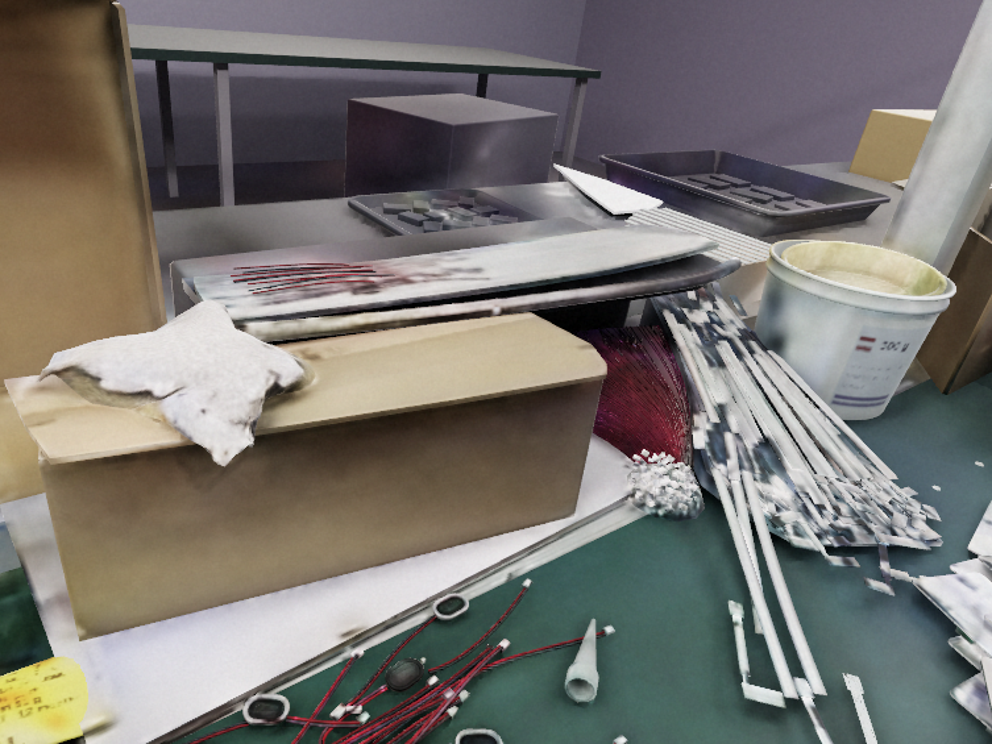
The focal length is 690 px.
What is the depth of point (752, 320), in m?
0.691
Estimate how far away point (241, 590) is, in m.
0.306
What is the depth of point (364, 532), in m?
0.322
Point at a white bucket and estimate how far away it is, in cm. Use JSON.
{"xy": [864, 353], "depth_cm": 48.8}
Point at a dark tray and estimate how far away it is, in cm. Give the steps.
Pixel: (758, 198)
Endpoints: (599, 155), (848, 222)
Size in pixels = sqrt((848 - 599)^2 + (222 - 155)^2) = 258 px
True size: about 39.5 cm
Depth = focal length * true size / size in pixels = 690 * 39.5 / 258 = 105.6 cm
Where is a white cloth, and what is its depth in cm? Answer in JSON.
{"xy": [183, 389], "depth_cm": 25.5}
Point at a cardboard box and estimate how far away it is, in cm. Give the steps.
Pixel: (402, 454)
Endpoints: (48, 509), (607, 367)
Size in pixels = sqrt((607 - 48)^2 + (509 - 367)^2) = 577 px
True size: about 24.0 cm
Depth = focal length * true size / size in pixels = 690 * 24.0 / 577 = 28.7 cm
